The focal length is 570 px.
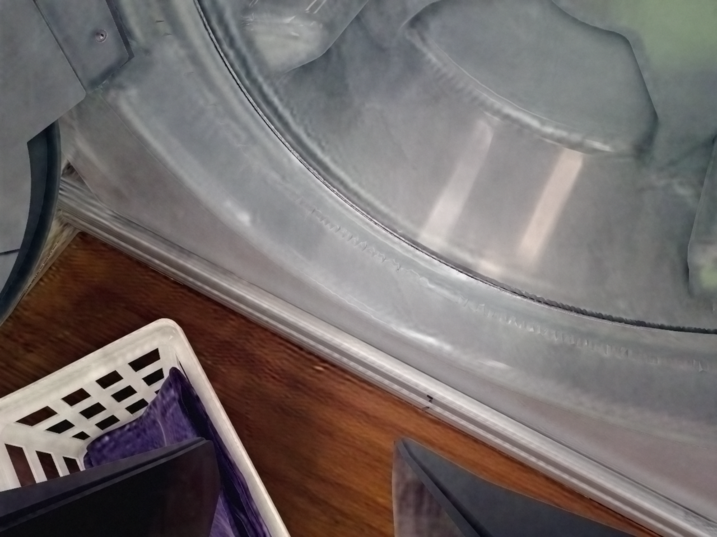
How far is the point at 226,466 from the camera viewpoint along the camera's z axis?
0.255m

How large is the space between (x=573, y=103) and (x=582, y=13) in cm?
6.2

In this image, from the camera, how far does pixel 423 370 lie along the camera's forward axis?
295 mm

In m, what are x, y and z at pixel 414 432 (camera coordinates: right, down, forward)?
(0.032, 0.094, 0.324)

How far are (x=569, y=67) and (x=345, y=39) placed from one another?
9.7 cm

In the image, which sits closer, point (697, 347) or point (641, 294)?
point (697, 347)

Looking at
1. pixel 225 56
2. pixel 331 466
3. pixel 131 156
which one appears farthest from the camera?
pixel 331 466

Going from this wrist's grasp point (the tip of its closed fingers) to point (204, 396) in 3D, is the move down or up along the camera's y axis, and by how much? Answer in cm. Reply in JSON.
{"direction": "down", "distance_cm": 2.9}

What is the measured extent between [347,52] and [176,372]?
164 millimetres

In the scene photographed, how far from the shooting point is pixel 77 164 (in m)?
0.271

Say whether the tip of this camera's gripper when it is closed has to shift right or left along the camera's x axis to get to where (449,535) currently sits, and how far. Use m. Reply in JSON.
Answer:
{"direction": "right", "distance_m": 0.016}

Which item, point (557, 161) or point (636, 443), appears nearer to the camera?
point (636, 443)

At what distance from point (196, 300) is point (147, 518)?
0.944 feet

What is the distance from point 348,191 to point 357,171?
10mm

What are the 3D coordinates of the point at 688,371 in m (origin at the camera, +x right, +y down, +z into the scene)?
(0.124, 0.039, 0.213)

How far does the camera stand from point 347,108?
24.6cm

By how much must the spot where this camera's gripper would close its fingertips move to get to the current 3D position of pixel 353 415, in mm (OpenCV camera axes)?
(6, 53, 231)

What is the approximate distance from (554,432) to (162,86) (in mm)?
233

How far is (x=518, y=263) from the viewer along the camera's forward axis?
0.828ft

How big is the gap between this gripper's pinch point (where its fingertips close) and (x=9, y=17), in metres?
0.134

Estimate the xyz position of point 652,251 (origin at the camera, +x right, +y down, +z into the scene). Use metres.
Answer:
(0.122, -0.007, 0.235)

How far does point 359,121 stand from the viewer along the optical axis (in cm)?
25.0

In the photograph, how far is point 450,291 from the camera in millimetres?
262

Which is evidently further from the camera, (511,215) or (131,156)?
(511,215)

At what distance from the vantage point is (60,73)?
0.167 m

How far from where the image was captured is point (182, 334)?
269 millimetres

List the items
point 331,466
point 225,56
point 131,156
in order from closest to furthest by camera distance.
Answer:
1. point 225,56
2. point 131,156
3. point 331,466
